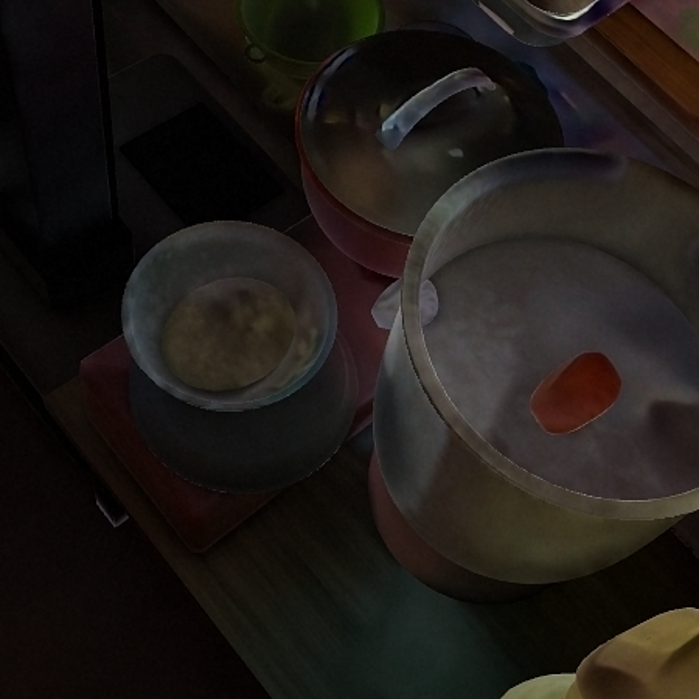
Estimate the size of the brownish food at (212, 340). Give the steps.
Physical size ≈ 13.9 cm
Opposite edges: (166, 364), (288, 303)
Size in pixels = √((288 − 166)² + (364 − 303)²) = 136 px
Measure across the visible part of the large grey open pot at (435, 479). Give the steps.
Physical size ≈ 33.7 cm
Opposite edges: (460, 180), (670, 527)
Size in pixels = √((670 − 460)² + (527 − 180)²) = 406 px
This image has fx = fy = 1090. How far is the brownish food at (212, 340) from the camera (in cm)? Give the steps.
Distance = focal length × physical size ÷ size in pixels = 1090 × 13.9 ÷ 136 = 111.4 cm
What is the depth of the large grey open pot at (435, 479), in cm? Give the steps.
Distance = focal length × physical size ÷ size in pixels = 1090 × 33.7 ÷ 406 = 90.5 cm
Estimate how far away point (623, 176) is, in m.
1.006
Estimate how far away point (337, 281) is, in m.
1.228
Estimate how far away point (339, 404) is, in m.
1.117
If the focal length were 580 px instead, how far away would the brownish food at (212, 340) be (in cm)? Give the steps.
Distance = focal length × physical size ÷ size in pixels = 580 × 13.9 ÷ 136 = 59.3 cm
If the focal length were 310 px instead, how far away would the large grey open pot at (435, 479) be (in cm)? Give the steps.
Distance = focal length × physical size ÷ size in pixels = 310 × 33.7 ÷ 406 = 25.7 cm
